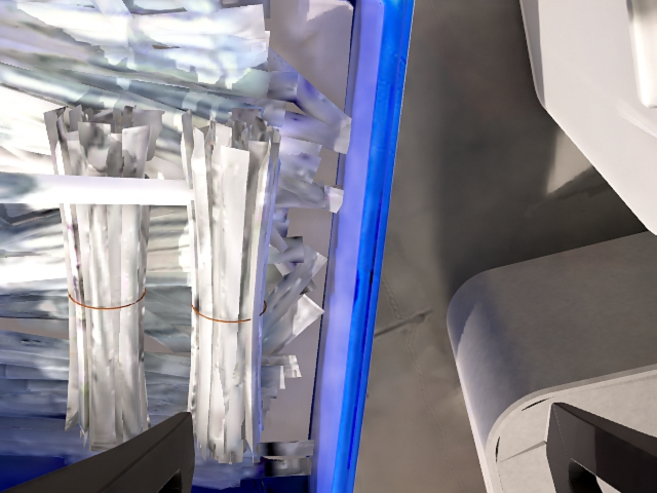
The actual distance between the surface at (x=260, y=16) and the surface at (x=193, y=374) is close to 284 millimetres.
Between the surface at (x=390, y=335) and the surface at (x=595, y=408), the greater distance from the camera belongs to the surface at (x=390, y=335).
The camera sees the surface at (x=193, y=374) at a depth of 585 millimetres.
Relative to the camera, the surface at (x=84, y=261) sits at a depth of 529 millimetres.
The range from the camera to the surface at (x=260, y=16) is 503 millimetres.
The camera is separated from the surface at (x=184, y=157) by 508 millimetres.
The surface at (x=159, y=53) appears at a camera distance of 510 millimetres.
